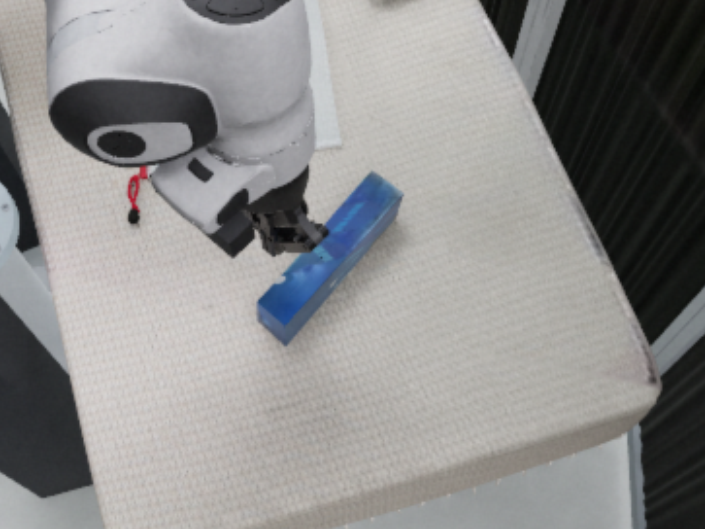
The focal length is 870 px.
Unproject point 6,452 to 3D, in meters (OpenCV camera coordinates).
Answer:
(-0.532, 0.287, 1.268)

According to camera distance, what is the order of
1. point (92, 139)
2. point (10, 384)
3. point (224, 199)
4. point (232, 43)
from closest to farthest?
point (232, 43) < point (92, 139) < point (224, 199) < point (10, 384)

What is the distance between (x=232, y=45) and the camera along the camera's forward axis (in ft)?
1.742

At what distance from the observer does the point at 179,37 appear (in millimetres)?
531

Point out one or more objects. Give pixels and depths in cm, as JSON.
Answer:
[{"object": "blue cookie box", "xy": [377, 205], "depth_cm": 93.9}]

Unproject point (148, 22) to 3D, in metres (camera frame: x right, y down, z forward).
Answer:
(-0.125, -0.146, 0.536)

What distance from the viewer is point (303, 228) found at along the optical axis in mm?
743

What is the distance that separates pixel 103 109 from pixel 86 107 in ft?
0.038

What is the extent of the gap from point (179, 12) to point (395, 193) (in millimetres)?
451

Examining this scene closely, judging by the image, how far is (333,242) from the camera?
91.8 cm

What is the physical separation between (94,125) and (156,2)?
0.084 metres

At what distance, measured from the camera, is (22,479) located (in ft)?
4.610

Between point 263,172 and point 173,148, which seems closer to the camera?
point 173,148

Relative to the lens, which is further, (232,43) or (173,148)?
(173,148)

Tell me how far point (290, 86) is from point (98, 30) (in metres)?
0.127

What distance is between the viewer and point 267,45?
539mm

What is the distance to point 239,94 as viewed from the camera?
56.5 centimetres

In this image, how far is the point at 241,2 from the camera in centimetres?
52.4
